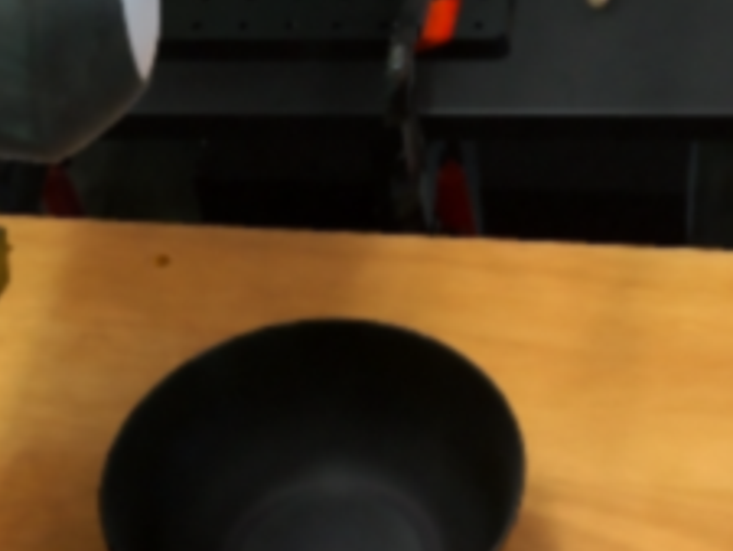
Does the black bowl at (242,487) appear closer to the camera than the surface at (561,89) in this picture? Yes
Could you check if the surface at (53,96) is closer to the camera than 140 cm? Yes
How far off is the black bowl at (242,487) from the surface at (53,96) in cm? 33.3 cm
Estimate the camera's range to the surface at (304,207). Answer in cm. 195.0 cm
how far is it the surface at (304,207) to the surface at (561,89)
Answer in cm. 83.6 cm
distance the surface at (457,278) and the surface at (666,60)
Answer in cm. 19.5 cm
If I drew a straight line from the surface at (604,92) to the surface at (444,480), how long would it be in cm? 28.7 cm
